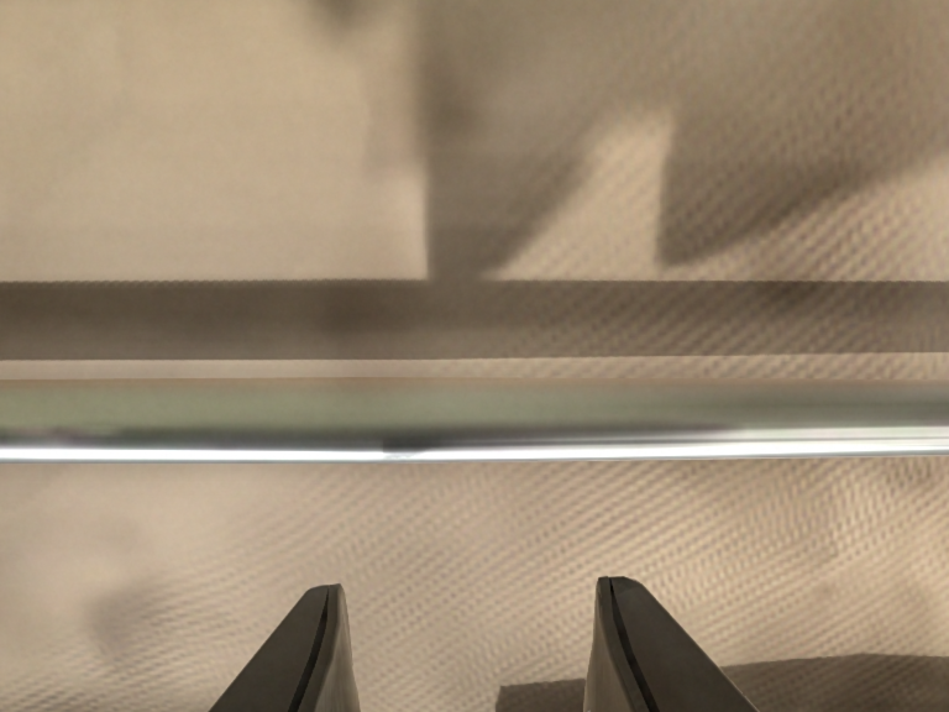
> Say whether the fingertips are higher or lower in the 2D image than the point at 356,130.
lower
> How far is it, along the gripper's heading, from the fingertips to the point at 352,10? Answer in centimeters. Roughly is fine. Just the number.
4
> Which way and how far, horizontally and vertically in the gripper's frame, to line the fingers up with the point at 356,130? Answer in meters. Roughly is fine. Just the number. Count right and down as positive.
-0.01, -0.04
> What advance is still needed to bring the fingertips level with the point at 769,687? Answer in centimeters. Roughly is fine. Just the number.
5
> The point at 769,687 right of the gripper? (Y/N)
Y
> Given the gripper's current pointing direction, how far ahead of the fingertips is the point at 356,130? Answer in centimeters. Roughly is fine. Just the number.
4
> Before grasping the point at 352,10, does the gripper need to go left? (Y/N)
Y
